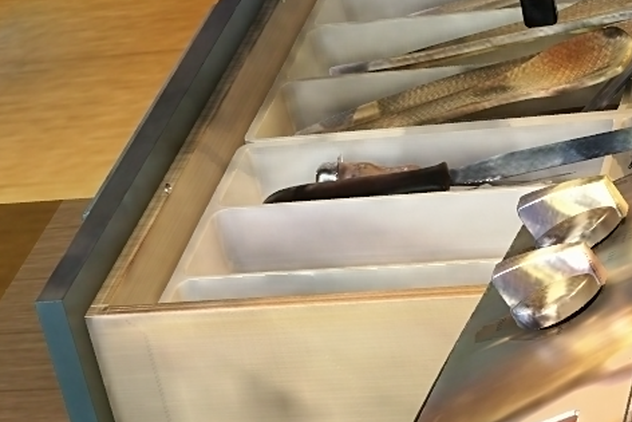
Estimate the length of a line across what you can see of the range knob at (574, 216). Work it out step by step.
Actual size ≈ 5.4 cm
Endpoints: (527, 228), (626, 203)
Size in the image = √((626 - 527)² + (228 - 203)²) = 102 px
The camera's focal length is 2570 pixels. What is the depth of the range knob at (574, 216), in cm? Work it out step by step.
Distance = focal length × actual size / size in the image = 2570 × 5.4 / 102 = 136.1 cm
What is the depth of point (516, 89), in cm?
183.5
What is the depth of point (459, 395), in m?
1.30
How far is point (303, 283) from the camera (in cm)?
167.5
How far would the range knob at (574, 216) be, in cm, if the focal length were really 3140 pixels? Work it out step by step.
Distance = focal length × actual size / size in the image = 3140 × 5.4 / 102 = 166.2 cm
